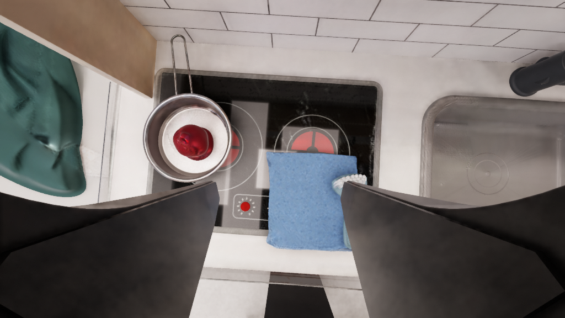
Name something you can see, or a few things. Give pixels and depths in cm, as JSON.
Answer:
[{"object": "blue cloth", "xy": [303, 177], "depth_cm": 34.2}, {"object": "silver metal pot", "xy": [157, 131], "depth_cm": 34.1}]

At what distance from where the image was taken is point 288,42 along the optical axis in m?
0.34

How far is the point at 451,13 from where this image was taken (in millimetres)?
264

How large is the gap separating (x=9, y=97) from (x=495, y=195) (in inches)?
44.67

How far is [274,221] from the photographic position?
33.9cm

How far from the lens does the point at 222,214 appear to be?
345 mm

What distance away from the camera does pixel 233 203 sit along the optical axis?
345mm

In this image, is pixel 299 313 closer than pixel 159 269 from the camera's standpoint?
No

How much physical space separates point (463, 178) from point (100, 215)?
46.1 centimetres

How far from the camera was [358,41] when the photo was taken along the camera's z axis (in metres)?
0.33

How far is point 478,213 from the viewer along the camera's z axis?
1.70 inches

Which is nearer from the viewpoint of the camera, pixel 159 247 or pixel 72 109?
pixel 159 247

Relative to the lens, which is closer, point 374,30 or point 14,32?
point 374,30

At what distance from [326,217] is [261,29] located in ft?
0.74

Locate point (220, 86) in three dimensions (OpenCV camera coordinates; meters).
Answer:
(-0.076, -0.089, 0.353)

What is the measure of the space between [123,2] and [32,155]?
2.497 feet

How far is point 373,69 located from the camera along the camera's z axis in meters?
0.36

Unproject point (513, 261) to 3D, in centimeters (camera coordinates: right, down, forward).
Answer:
(2.9, 1.3, 3.6)
